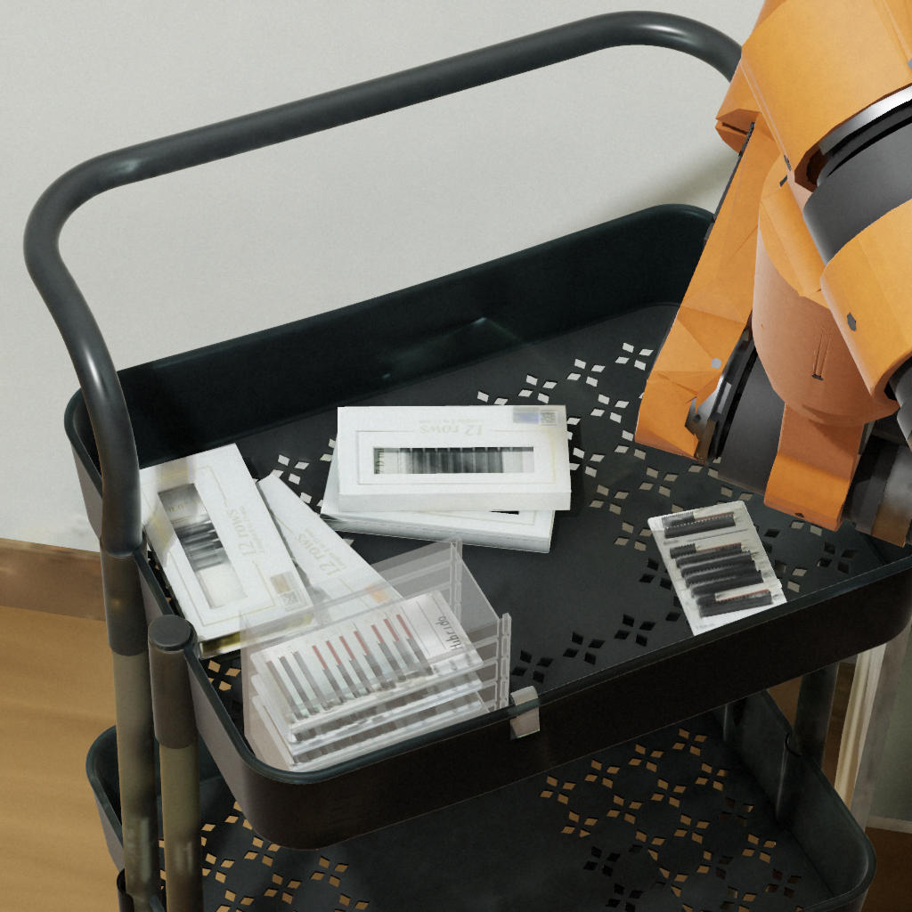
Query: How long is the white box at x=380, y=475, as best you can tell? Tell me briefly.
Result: Probably 0.12 metres.
